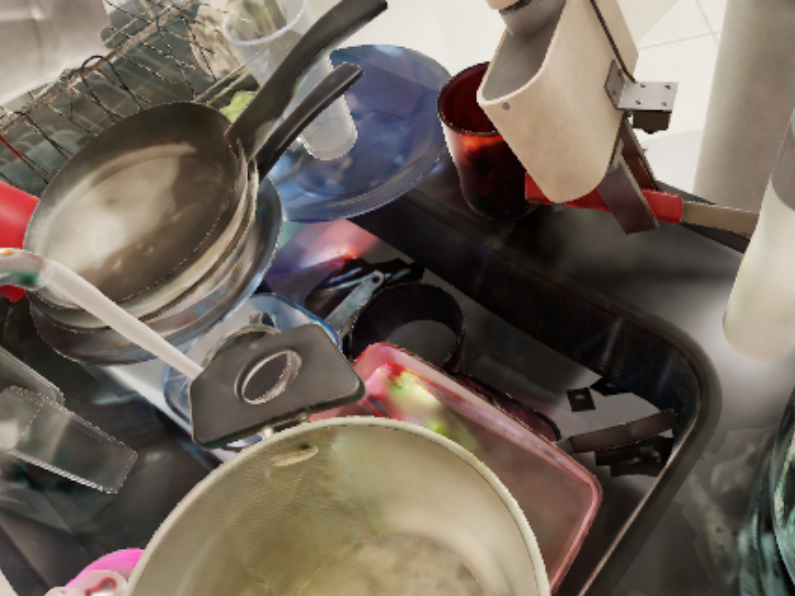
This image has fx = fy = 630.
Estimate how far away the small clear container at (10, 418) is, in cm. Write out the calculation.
Actual size ≈ 4.2 cm
Opposite edges: (45, 468), (68, 411)
Size in pixels = √((68 − 45)² + (468 − 411)²) = 61 px
Depth = focal length × actual size ÷ size in pixels = 630 × 4.2 ÷ 61 = 43.4 cm
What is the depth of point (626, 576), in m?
0.420
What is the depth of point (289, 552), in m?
0.325
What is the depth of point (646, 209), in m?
0.471
